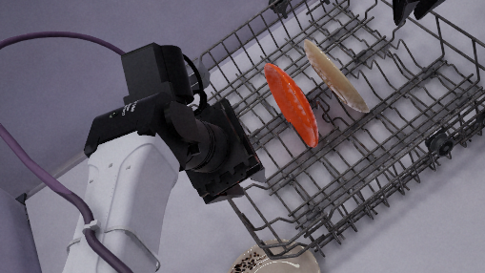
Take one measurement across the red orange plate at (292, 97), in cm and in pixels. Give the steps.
Physical size ≈ 14.4 cm
Edge pixels: (268, 63), (317, 143)
Size in pixels = √((317 - 268)² + (143 - 63)²) = 94 px
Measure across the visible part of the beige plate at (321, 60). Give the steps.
Physical size ≈ 14.1 cm
Edge pixels: (304, 44), (364, 112)
Size in pixels = √((364 - 304)² + (112 - 44)²) = 91 px
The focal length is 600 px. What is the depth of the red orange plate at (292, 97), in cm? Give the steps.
Distance = focal length · physical size / size in pixels = 600 · 14.4 / 94 = 91.9 cm
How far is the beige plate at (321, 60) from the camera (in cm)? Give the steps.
Distance = focal length · physical size / size in pixels = 600 · 14.1 / 91 = 93.0 cm
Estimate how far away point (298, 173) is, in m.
0.951
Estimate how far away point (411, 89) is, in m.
0.975
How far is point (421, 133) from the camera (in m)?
0.915
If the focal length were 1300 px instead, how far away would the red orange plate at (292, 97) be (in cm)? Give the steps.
Distance = focal length · physical size / size in pixels = 1300 · 14.4 / 94 = 199.1 cm
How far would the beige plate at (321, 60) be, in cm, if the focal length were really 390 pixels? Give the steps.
Distance = focal length · physical size / size in pixels = 390 · 14.1 / 91 = 60.4 cm
